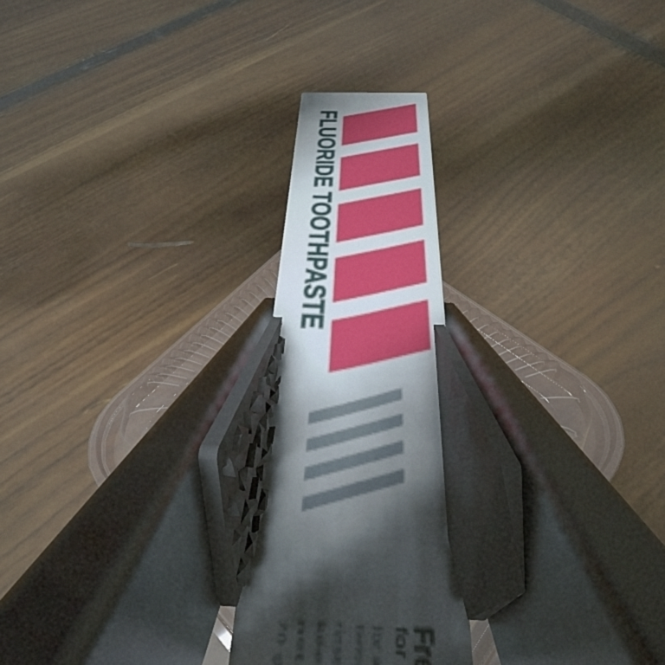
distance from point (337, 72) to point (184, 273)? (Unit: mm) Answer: Roughly 201 millimetres
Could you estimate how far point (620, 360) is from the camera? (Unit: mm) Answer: Roughly 199 millimetres
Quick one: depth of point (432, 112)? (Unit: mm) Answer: Roughly 283 millimetres
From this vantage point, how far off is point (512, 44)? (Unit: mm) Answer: Roughly 313 millimetres
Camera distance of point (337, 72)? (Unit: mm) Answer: Roughly 307 millimetres
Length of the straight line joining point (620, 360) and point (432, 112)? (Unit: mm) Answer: Roughly 202 millimetres
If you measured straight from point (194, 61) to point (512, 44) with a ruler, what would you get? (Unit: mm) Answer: Roughly 250 millimetres
